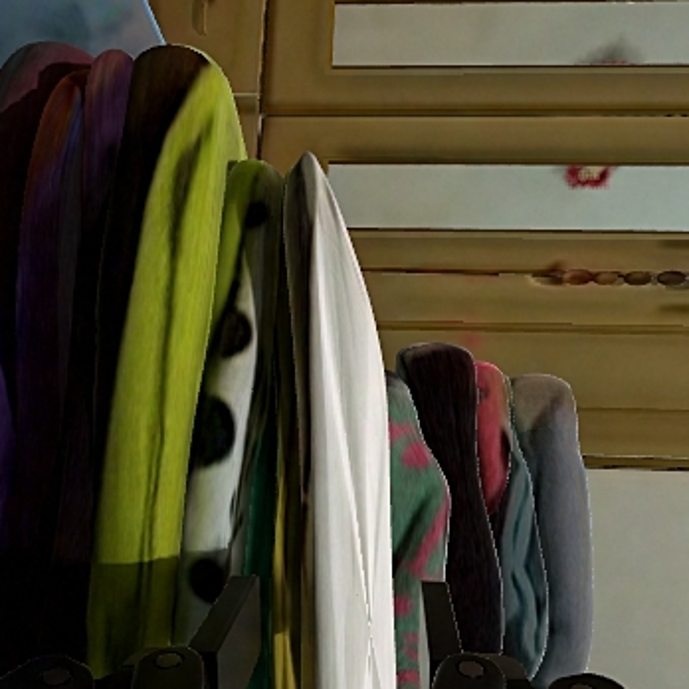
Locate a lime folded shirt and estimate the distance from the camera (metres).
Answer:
(153, 276), 0.182 metres

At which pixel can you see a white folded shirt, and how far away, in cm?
(341,367), 22.8 cm

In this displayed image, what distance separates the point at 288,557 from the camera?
18.2 centimetres

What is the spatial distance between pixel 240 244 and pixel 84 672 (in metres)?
0.14

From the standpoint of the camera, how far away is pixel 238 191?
213mm

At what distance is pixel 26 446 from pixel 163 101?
0.11 meters

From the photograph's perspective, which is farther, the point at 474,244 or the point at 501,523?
the point at 474,244

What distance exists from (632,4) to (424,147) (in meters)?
0.43

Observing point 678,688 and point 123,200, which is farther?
point 678,688

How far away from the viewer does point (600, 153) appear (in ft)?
3.49

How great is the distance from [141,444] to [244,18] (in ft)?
3.85

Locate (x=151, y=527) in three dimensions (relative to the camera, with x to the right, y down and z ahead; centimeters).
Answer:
(-5.3, 5.0, 16.6)

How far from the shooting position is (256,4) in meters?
1.18

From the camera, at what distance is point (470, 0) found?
114.3 cm

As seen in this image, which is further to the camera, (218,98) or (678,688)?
(678,688)

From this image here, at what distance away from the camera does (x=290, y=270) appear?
0.641ft

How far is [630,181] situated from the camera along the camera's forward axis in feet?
3.41

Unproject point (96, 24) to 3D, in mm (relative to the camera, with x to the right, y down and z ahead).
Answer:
(-108, -137, 292)

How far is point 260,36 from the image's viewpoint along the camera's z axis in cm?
116.2
